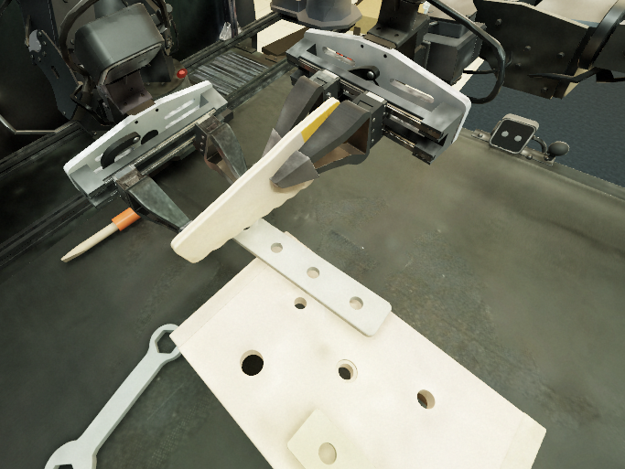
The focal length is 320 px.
The estimated depth of the wrench at pixel x=122, y=399 from the camera is 0.29 m.
Looking through the camera, the spot at pixel x=313, y=271 is about 0.26 m away.
Measured in 3D, the distance from the screwdriver at pixel x=105, y=232 to the wrench at pixel x=122, y=399 is 0.21 m.
The depth of the screwdriver at pixel x=105, y=232 is 0.38 m.
